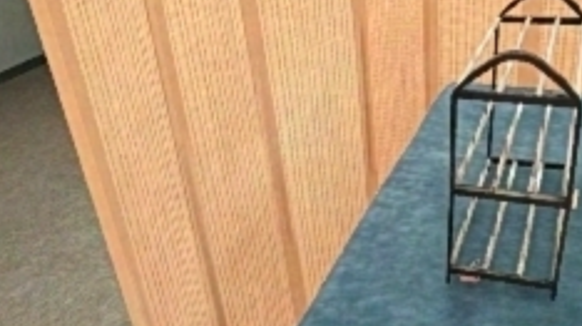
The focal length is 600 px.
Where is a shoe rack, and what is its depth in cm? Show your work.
Position in the image: (531, 197)
Endpoints: (450, 136), (578, 144)
Size in the image = sqrt((578 - 450)**2 + (144 - 136)**2) = 128 px
Real size ~ 18.8 cm
Distance = focal length * real size / size in the image = 600 * 18.8 / 128 = 88.1 cm
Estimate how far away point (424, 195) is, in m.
1.314
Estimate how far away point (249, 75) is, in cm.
136.8
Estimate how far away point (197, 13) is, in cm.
112.3
